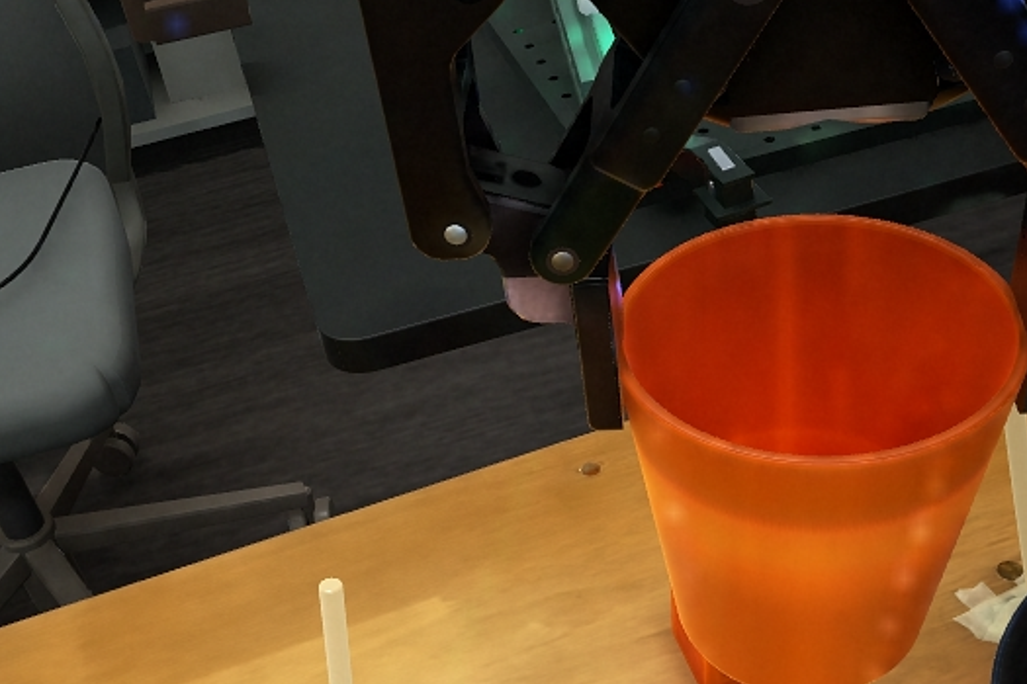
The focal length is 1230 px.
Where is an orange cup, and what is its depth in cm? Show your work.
Pixel: (836, 405)
Opposite edges: (786, 215), (900, 660)
Apparent size = √((900 − 786)² + (660 − 215)²) = 459 px
True size ≈ 9.8 cm
Depth = focal length × true size ÷ apparent size = 1230 × 9.8 ÷ 459 = 26.3 cm
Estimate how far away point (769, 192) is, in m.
0.608
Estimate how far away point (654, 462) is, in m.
0.236
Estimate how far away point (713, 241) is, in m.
0.260
